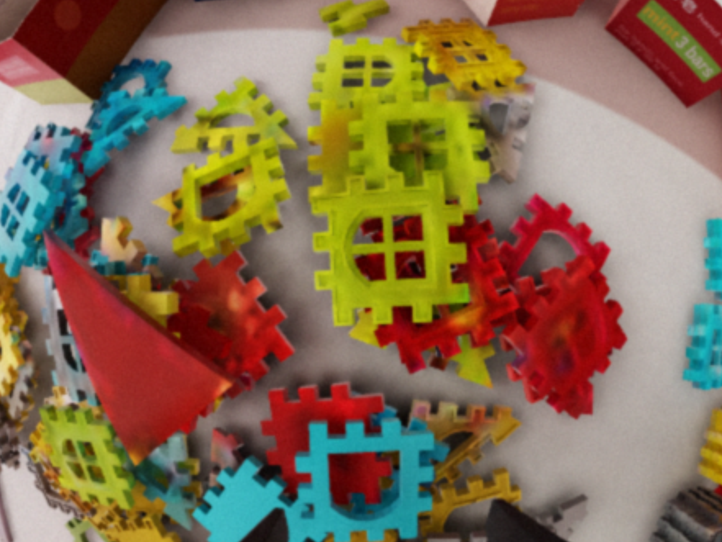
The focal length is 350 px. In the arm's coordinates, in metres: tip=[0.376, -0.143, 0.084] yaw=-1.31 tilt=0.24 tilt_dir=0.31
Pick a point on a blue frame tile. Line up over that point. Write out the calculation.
Blue frame tile: at (342, 524)
Going straight down, the gripper lands at: (384, 473)
Offset right in the picture ≈ -0.016 m
Offset up in the picture ≈ -0.017 m
Picture right, in the arm's axes = (cos(yaw), sin(yaw)) = (cos(-1.31), sin(-1.31)) = (0.258, -0.966)
Picture up, in the arm's axes = (-sin(yaw), cos(yaw)) = (0.966, 0.258)
Move = offset right × picture right + offset up × picture up = -0.016 × (0.258, -0.966) + (-0.017) × (0.966, 0.258) = (-0.021, 0.011) m
Target = tip + move = (0.376, -0.143) + (-0.021, 0.011) = (0.355, -0.132) m
Length of the move = √((-0.021)² + 0.011²) = 0.024 m
Already lined up (within 0.02 m)? 0.024 ≥ 0.02, so no
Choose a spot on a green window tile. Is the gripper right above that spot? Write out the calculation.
Green window tile: at (115, 477)
Going straight down, the gripper lands at: (384, 473)
Offset right in the picture ≈ -0.119 m
Offset up in the picture ≈ -0.011 m
Picture right, in the arm's axes = (cos(yaw), sin(yaw)) = (cos(-1.31), sin(-1.31)) = (0.258, -0.966)
Picture up, in the arm's axes = (-sin(yaw), cos(yaw)) = (0.966, 0.258)
Move = offset right × picture right + offset up × picture up = -0.119 × (0.258, -0.966) + (-0.011) × (0.966, 0.258) = (-0.041, 0.112) m
Target = tip + move = (0.376, -0.143) + (-0.041, 0.112) = (0.335, -0.031) m
Length of the move = √((-0.041)² + 0.112²) = 0.119 m
Lined up (within 0.02 m)? 0.119 ≥ 0.02, so no
